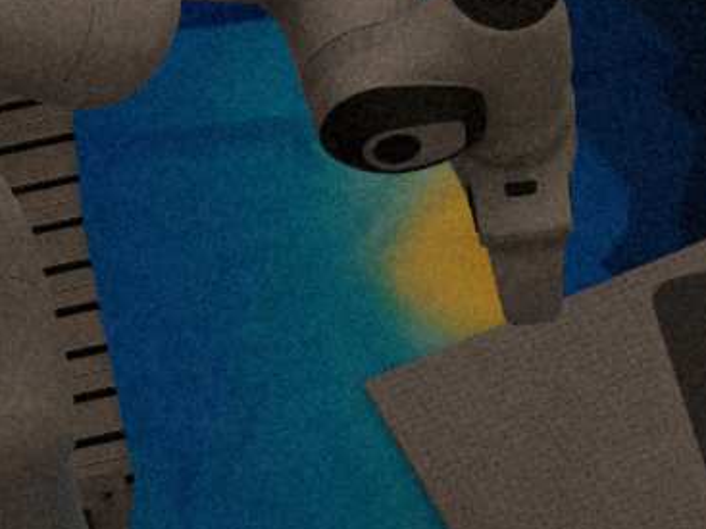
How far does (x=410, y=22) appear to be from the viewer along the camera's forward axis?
426.5cm

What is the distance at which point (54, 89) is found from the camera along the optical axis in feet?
13.587

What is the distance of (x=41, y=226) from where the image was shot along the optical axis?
4.934 meters

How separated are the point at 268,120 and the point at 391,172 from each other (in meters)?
0.686

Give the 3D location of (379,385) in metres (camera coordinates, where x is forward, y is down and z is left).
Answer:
(4.824, 0.090, -0.020)

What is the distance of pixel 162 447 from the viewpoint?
4.801 meters

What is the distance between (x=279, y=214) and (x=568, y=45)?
0.667m

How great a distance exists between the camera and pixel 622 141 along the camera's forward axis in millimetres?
4954

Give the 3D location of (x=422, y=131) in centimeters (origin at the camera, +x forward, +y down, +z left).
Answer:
(427.0, -8.7, -4.5)

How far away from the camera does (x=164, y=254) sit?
4.908m

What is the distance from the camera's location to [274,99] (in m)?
4.990

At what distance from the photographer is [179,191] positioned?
494.2 cm

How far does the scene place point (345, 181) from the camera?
16.206 ft

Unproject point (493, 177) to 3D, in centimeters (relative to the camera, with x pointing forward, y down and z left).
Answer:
(434.4, -5.8, -9.4)
